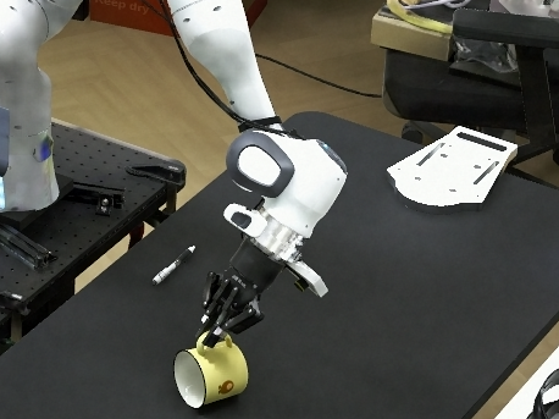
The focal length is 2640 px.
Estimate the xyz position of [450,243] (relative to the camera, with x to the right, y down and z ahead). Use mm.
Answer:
(299, 60, 4601)

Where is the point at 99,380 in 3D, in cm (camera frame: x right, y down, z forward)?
(-28.6, 27.2, 419.1)

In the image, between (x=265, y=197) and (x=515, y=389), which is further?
(x=515, y=389)

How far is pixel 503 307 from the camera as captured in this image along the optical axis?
14.567ft

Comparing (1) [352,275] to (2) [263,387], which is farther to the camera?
(1) [352,275]

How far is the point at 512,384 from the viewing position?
553.3 cm

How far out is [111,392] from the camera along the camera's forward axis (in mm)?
4165

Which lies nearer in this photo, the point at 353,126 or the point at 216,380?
the point at 216,380

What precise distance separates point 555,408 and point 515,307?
28.7 centimetres

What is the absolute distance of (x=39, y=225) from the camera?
14.966 feet

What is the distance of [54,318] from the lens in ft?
14.212

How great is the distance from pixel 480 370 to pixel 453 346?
0.253ft

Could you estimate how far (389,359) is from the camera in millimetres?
4289

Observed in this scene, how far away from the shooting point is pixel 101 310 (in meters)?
4.358

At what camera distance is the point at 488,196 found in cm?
473.3

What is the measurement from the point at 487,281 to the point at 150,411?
69.9 cm

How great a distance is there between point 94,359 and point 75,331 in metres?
0.085
